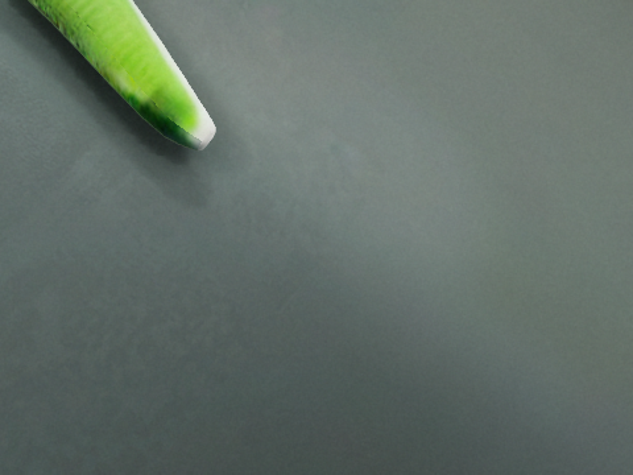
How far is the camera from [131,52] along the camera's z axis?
14.82 inches

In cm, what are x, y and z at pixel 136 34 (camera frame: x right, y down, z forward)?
(-3.2, -3.6, 37.8)

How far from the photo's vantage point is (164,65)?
0.377 meters

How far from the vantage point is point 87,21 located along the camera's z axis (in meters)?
0.379

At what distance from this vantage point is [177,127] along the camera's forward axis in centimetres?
37.4

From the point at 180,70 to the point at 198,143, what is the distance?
14mm

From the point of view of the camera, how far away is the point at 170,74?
1.234 feet

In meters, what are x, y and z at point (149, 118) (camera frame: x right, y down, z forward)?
(-0.029, -0.021, 0.376)

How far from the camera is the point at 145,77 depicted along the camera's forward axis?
37.5cm

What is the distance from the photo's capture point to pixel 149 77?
0.375 m

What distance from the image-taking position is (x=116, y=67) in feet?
1.237

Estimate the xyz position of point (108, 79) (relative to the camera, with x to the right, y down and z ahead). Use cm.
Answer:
(-3.7, -2.8, 38.0)

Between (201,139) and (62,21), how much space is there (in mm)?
34

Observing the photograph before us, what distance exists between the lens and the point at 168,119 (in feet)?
1.227

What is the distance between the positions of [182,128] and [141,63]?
0.014 m

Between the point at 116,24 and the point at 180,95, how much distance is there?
1.7cm
